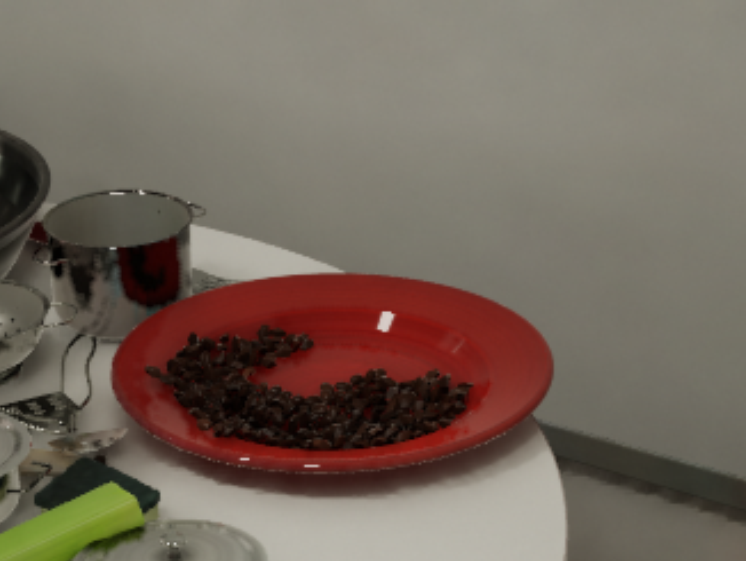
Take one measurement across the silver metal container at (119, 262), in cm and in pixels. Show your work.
True span ≈ 9.8 cm
Edges: (38, 249), (191, 275)
Apparent span = √((191 − 38)² + (275 − 249)²) = 155 px
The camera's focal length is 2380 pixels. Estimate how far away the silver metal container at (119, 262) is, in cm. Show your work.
Distance = focal length × true span / apparent span = 2380 × 9.8 / 155 = 150.5 cm
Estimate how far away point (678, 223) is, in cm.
156.1
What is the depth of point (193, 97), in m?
1.778
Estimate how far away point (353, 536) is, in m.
1.270
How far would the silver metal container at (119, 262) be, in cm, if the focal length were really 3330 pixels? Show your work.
Distance = focal length × true span / apparent span = 3330 × 9.8 / 155 = 210.5 cm
